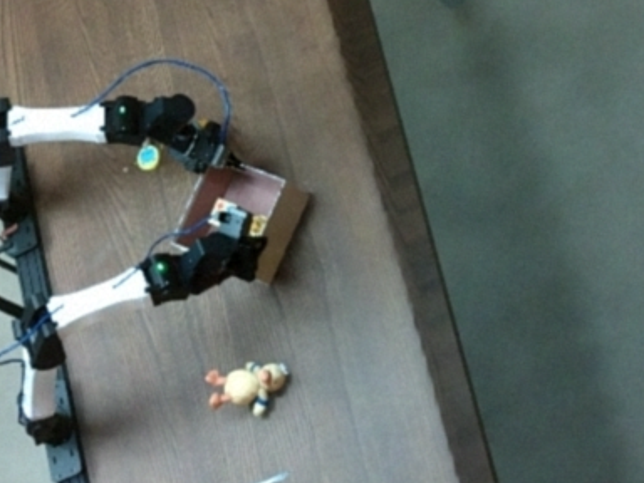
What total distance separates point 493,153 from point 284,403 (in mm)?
1076

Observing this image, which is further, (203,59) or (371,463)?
(203,59)

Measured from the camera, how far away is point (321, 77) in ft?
14.994

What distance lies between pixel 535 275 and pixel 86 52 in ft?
3.550

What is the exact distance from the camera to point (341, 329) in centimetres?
437.5

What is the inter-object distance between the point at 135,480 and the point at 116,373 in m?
0.227

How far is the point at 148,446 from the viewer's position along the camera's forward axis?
4.502 meters

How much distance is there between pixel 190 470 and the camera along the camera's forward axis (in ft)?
14.567

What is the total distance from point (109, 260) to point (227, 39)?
50.3cm

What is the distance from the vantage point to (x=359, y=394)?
169.84 inches

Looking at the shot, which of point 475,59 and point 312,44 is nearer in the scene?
point 312,44

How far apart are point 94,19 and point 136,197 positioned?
43.2cm

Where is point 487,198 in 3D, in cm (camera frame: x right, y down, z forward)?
(36.7, -9.5, 519.6)

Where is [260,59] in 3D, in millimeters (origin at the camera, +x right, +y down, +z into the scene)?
(-121, -361, 4653)

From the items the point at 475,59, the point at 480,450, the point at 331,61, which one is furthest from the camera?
the point at 475,59

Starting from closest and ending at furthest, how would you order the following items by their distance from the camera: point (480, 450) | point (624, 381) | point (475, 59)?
point (480, 450) < point (624, 381) < point (475, 59)

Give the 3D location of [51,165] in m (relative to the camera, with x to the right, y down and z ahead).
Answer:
(-0.557, -0.157, 4.826)

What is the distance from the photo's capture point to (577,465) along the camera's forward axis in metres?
4.898

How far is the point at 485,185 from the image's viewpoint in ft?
17.088

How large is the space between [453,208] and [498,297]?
0.249m

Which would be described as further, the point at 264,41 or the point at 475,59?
the point at 475,59

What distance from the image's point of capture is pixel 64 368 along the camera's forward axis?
464.5cm

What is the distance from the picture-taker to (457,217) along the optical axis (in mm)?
5219
